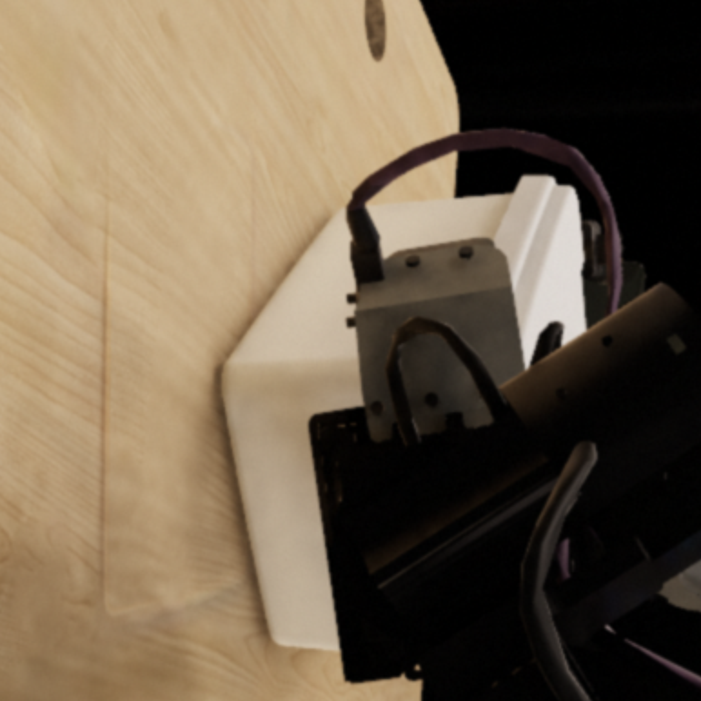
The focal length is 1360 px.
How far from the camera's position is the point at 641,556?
14.47 inches

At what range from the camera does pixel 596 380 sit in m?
0.384

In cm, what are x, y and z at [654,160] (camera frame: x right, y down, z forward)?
(46.1, -28.7, 204.3)

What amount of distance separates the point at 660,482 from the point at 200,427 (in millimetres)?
268

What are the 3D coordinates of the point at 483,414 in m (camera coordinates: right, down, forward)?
(0.048, 0.023, 0.495)

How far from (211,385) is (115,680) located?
14.5 cm

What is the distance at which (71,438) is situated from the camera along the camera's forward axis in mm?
489

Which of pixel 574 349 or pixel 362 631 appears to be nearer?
pixel 574 349

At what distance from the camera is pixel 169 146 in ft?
1.873

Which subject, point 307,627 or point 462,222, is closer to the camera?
point 307,627

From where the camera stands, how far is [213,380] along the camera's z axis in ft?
2.018

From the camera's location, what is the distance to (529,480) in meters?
0.376

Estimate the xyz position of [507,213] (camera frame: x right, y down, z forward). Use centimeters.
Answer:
(8.1, -7.0, 69.5)

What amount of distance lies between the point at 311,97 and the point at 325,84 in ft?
0.097

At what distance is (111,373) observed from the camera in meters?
0.519

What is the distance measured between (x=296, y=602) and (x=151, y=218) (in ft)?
0.683

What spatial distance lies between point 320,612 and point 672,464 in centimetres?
30.6

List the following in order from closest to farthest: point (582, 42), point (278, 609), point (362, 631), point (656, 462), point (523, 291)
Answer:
1. point (656, 462)
2. point (362, 631)
3. point (523, 291)
4. point (278, 609)
5. point (582, 42)

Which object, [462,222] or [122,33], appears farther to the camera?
[462,222]

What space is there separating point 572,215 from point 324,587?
0.807ft

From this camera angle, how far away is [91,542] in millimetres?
503

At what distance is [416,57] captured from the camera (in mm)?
991

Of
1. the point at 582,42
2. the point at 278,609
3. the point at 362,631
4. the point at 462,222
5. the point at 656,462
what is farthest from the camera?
the point at 582,42
